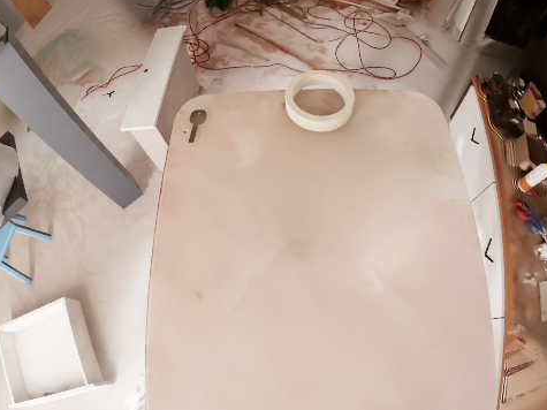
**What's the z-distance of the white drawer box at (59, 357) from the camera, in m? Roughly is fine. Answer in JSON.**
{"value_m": 1.28}

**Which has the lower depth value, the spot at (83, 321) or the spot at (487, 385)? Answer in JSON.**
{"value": "spot at (487, 385)"}

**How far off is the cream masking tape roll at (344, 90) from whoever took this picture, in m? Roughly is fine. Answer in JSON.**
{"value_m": 0.40}

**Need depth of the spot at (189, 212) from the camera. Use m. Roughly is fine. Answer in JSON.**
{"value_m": 0.37}

